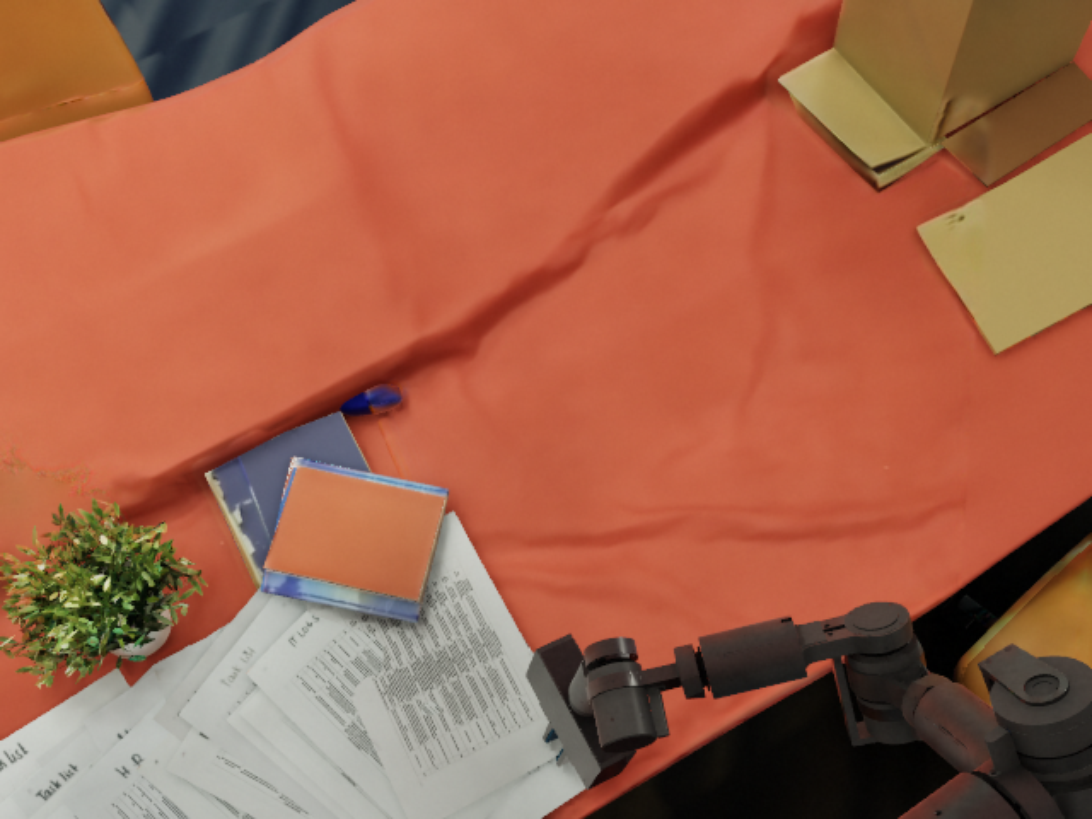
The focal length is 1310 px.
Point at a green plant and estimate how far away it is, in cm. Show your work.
Position in the image: (92, 613)
Endpoints: (5, 654), (161, 537)
Apparent size = √((161 − 5)² + (654 − 537)²) = 195 px
True size ≈ 21.6 cm
Distance = focal length × true size / apparent size = 1310 × 21.6 / 195 = 145.1 cm
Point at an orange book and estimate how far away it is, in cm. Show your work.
Position in the image: (354, 550)
Endpoints: (281, 517), (431, 549)
Apparent size = √((431 − 281)² + (549 − 517)²) = 153 px
True size ≈ 19.1 cm
Distance = focal length × true size / apparent size = 1310 × 19.1 / 153 = 163.5 cm
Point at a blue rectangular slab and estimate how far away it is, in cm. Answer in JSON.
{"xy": [307, 592], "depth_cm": 159.4}
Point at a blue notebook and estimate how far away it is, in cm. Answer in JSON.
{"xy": [261, 480], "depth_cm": 166.7}
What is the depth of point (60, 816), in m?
1.512
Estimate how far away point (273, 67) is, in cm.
199.9
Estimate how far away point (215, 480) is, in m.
1.667
